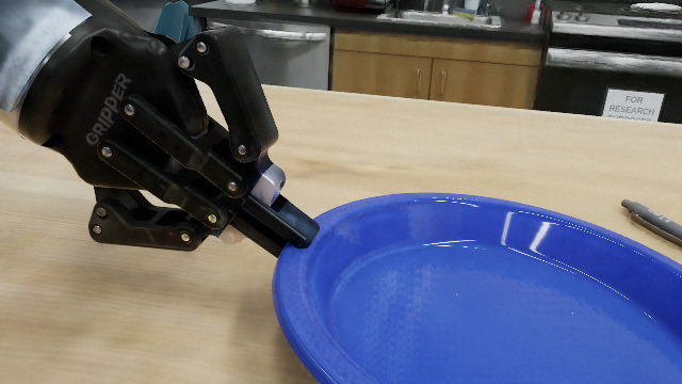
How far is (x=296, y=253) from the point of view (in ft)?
0.917

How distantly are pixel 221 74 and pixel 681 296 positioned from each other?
24.7 centimetres

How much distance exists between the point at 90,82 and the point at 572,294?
10.40 inches

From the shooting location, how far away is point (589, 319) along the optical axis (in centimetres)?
30.1

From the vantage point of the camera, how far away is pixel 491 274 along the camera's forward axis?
1.084 feet

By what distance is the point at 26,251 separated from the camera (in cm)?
35.0

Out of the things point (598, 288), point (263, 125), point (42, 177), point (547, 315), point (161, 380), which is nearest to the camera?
point (161, 380)

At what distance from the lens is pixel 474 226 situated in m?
0.360

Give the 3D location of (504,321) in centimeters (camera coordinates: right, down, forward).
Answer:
(7.9, 6.2, 29.0)

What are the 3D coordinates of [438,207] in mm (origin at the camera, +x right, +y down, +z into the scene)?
(58, 9, 356)

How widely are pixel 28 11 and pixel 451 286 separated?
0.768ft

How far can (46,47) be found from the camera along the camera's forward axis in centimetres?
24.9

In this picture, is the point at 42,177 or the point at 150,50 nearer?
the point at 150,50

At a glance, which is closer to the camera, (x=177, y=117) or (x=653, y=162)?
(x=177, y=117)

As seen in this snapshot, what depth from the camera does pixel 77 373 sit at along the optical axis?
0.256 meters

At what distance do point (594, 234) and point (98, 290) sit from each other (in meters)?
0.274

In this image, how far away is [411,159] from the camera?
1.718 feet
